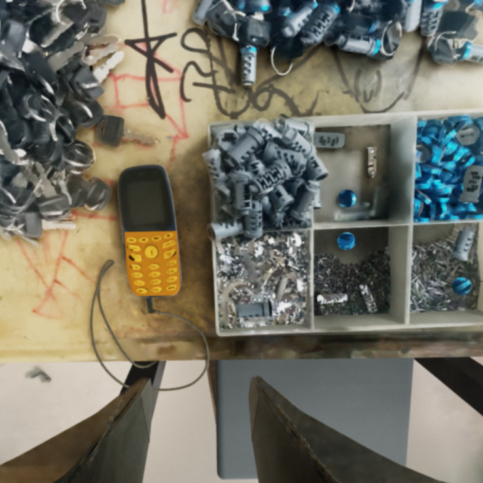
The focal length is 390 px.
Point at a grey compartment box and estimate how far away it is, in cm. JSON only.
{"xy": [396, 141], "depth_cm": 33.9}
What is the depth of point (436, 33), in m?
0.34
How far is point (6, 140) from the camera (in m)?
0.32
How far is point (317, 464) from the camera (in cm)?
5.9
